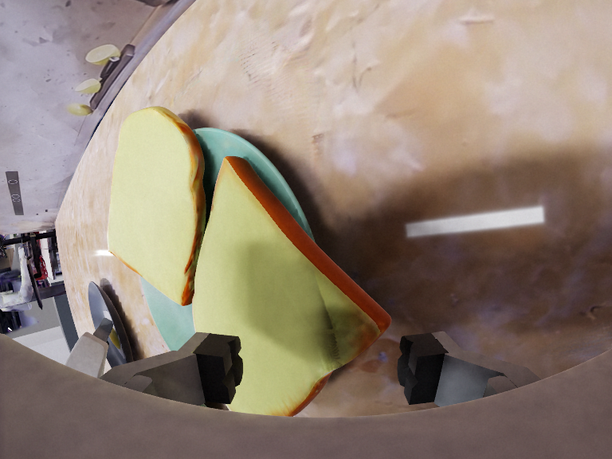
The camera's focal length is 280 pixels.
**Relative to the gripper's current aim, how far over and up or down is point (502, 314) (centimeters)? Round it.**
7 cm to the right and 1 cm up

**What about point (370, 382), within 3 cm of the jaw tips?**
Nope

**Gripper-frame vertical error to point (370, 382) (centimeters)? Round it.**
4 cm down

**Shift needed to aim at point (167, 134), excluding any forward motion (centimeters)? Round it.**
8 cm to the left and 9 cm up

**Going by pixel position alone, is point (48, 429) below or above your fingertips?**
Below

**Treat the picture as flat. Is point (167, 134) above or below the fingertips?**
Above

